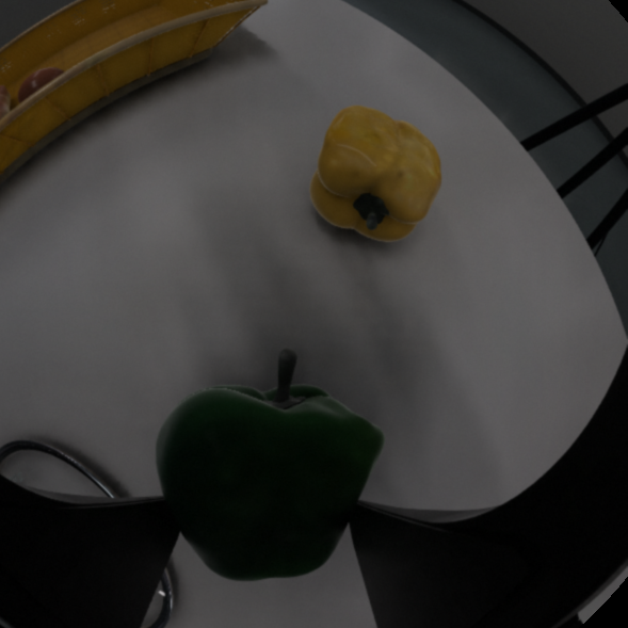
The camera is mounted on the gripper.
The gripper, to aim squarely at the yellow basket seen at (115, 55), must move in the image up.
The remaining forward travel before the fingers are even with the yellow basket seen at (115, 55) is 111mm.
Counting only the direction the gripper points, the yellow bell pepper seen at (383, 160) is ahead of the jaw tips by 47mm.
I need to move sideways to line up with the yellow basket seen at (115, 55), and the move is 127mm left.
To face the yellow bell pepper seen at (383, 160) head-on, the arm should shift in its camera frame up.
